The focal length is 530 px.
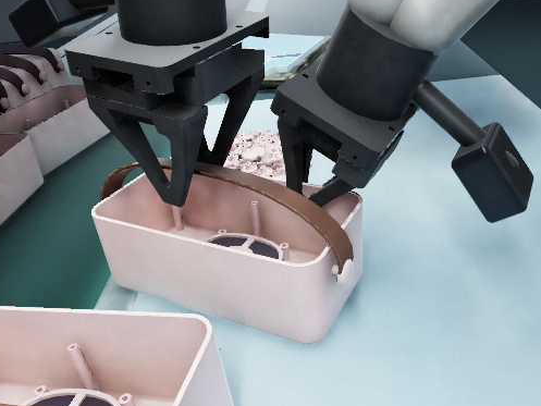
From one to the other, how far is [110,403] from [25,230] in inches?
11.86

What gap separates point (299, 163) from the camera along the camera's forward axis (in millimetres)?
346

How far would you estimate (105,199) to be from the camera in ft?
1.213

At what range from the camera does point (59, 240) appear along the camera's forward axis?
49.6cm

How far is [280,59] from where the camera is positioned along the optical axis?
785 mm

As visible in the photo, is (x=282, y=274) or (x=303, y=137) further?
(x=303, y=137)

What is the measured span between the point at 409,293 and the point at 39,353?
8.83 inches

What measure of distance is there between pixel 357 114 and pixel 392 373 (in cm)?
14.2

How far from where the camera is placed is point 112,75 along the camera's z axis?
27.8 centimetres

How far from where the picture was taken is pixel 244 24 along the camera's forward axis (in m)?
0.290

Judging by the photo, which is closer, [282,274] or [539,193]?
[282,274]

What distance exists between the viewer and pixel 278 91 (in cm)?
27.9

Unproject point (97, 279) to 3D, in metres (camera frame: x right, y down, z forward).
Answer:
(-0.141, 0.062, 0.435)

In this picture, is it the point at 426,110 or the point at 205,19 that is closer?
the point at 205,19

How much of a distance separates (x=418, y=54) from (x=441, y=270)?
0.530ft

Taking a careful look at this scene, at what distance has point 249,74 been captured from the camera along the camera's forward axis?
30.0 cm

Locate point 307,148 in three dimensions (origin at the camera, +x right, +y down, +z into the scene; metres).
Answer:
(0.025, -0.036, 0.351)
